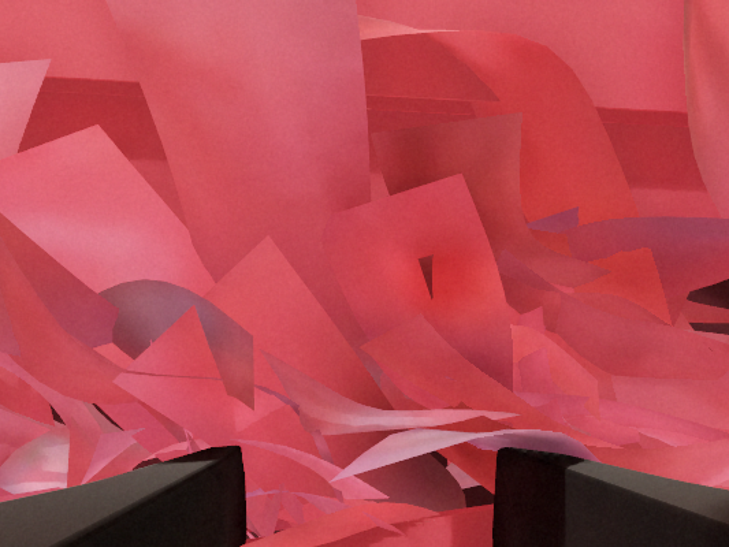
Query: Camera distance of pixel <468, 285>, in cm? Reply in plain English.
Result: Roughly 7.3 cm from the viewpoint.
Query: How far into the scene is pixel <216, 346>, counting from the camera, in cm? Reply in plain English.
Result: 7.1 cm or so.
Query: Could you tell me how far apart pixel <547, 360> and pixel <216, 346> really are, in cm? Reply in plain English.
Result: approx 3.9 cm
Query: Could you work out the distance between pixel <468, 285> and pixel <231, 502>, in cm? Reply in plain English.
Result: About 3.4 cm apart.
